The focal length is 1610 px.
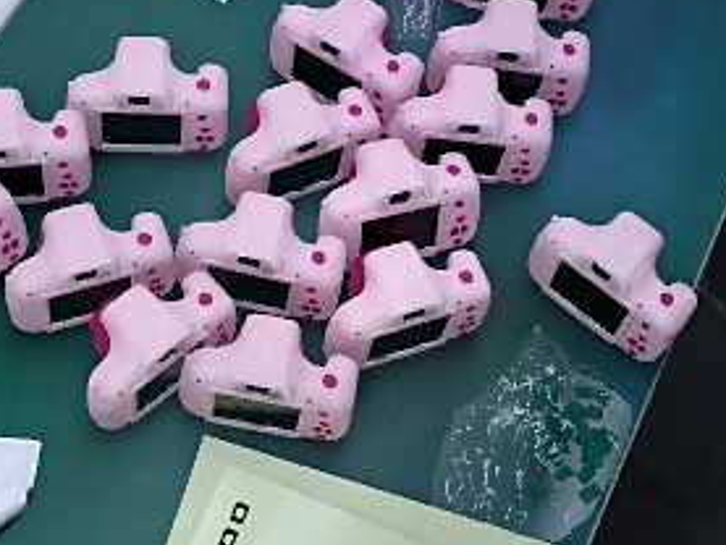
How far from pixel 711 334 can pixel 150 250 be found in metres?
0.709

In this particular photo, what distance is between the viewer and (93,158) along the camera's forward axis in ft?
2.813

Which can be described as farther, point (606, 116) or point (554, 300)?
point (606, 116)

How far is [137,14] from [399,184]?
0.676ft

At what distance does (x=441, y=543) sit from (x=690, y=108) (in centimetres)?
29.9

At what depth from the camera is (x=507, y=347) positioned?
0.840 m

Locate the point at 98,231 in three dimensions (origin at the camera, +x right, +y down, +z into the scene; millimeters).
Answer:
(-128, -20, 771)

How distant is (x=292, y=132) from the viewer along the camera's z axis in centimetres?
80.8

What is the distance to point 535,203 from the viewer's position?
0.879 metres

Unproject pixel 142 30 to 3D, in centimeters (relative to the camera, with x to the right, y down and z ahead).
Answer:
(-12.4, -13.7, 89.7)

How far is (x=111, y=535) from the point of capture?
0.770m

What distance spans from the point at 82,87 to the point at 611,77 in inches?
12.01

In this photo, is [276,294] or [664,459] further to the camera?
[664,459]

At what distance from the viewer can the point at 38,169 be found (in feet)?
2.652

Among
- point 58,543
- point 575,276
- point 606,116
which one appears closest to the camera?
point 58,543

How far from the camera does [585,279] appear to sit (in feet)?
2.680

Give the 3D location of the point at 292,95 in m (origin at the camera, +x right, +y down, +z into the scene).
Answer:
(-0.036, -0.091, 0.818)

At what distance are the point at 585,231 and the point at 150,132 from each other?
0.232 m

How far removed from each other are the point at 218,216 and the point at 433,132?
0.122 metres

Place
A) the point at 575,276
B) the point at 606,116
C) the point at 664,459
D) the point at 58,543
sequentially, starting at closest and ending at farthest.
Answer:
1. the point at 58,543
2. the point at 575,276
3. the point at 606,116
4. the point at 664,459

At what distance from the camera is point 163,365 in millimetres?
760

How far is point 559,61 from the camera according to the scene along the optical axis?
858 millimetres

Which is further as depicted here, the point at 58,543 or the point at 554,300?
the point at 554,300
